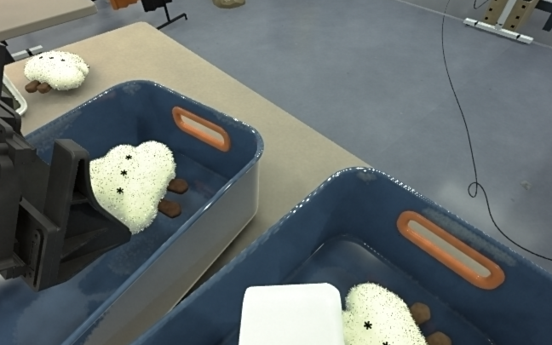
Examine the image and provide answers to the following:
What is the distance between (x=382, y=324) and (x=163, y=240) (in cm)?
22.2

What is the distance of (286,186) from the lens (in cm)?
37.0

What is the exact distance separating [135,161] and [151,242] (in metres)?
0.09

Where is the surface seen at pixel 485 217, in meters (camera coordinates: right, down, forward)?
(0.965, 0.212, 1.401)

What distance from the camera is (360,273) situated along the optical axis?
0.29m

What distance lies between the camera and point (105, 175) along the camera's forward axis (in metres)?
0.28

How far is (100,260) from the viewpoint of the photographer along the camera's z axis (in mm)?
305

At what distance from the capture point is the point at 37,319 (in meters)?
0.27

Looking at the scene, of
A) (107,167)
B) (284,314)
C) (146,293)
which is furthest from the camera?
(107,167)

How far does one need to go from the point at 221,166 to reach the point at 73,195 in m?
0.18

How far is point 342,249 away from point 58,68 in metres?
0.49

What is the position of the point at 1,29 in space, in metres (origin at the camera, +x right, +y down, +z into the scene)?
(-0.758, -0.392, 0.883)

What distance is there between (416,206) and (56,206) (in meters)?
0.25

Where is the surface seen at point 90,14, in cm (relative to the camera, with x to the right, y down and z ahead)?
(-57.8, -49.2, 100.0)

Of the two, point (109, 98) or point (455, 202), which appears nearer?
point (109, 98)

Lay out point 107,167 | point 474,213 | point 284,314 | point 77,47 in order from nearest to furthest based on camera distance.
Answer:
point 284,314 → point 107,167 → point 77,47 → point 474,213

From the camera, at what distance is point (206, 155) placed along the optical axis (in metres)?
0.37

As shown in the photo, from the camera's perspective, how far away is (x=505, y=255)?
20.8cm

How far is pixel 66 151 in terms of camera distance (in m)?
0.18

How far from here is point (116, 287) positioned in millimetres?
286

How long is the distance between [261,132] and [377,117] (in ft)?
5.33

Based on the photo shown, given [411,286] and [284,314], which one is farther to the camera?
[411,286]

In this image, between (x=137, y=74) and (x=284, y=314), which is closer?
(x=284, y=314)
